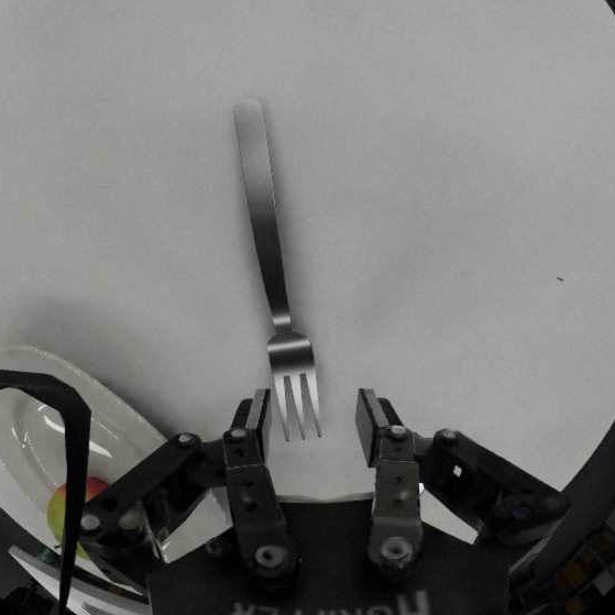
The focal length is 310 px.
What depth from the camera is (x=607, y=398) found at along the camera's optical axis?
7.77 inches

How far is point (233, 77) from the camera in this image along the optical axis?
0.134 metres

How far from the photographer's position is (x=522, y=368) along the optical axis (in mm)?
180

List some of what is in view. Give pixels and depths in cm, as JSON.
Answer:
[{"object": "silver fork", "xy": [256, 175], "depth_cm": 14.4}]

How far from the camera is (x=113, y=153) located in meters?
0.142

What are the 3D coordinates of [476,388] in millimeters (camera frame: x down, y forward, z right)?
(58, 182, 115)

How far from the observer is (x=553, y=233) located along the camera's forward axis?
15.8cm

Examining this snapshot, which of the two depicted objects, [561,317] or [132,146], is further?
[561,317]

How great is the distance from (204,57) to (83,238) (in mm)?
136

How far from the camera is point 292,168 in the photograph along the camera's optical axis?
0.487ft

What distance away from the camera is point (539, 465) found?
20.9 cm

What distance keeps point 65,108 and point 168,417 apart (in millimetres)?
229

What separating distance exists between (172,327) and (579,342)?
0.300 meters

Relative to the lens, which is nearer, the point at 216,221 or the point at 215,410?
the point at 216,221

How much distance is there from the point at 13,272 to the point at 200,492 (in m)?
0.218

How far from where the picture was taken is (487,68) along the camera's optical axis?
13.1cm

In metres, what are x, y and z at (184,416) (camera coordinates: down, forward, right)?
(0.074, 0.183, -0.080)
